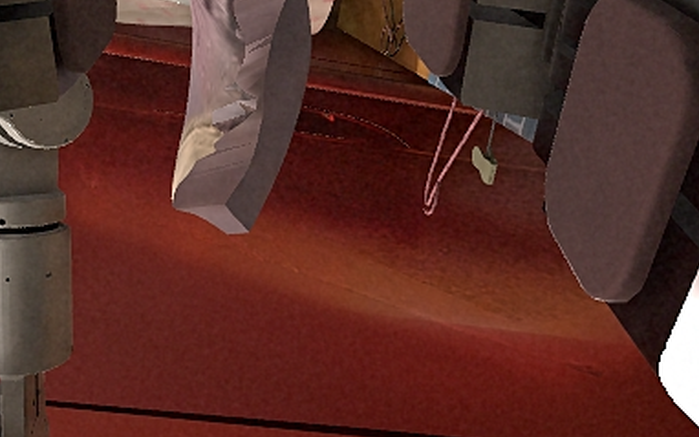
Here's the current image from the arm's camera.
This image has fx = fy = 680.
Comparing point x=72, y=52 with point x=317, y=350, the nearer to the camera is point x=72, y=52.
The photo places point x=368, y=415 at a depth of 117 cm.
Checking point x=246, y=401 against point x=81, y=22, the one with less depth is point x=81, y=22.
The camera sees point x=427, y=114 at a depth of 98 cm.
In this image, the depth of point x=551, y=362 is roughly 119 cm.
